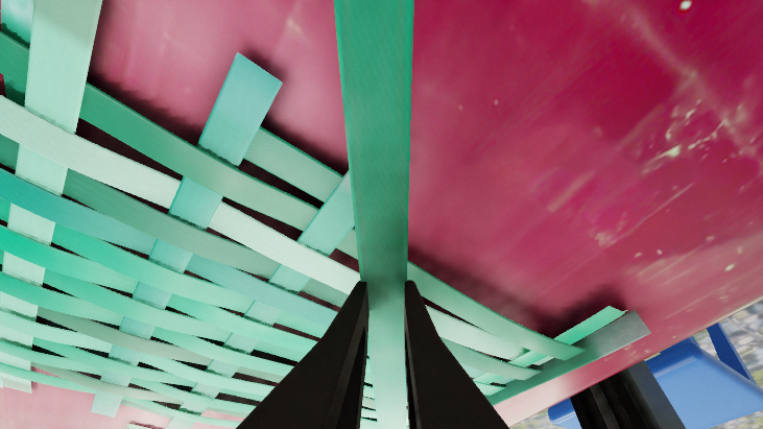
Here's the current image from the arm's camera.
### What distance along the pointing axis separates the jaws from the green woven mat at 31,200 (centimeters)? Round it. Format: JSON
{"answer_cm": 3}

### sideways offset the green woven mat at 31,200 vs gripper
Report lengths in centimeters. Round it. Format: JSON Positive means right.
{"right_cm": -14}

